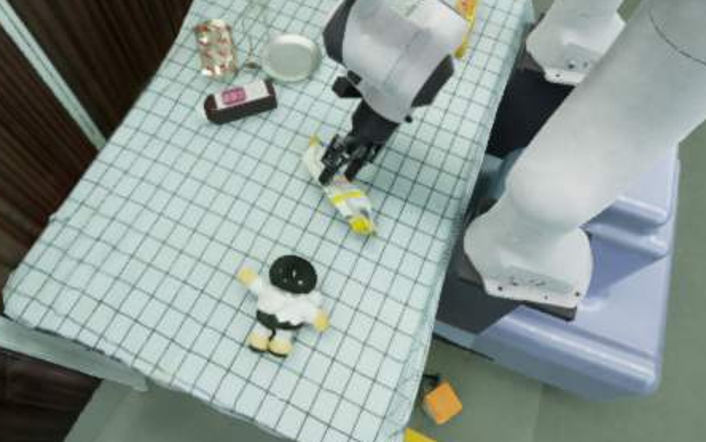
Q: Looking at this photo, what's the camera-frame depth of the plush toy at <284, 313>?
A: 0.781 meters
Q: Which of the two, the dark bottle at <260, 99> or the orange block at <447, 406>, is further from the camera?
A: The orange block
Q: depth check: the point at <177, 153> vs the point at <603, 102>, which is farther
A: The point at <177, 153>
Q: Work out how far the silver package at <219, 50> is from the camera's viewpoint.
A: 1.023 meters
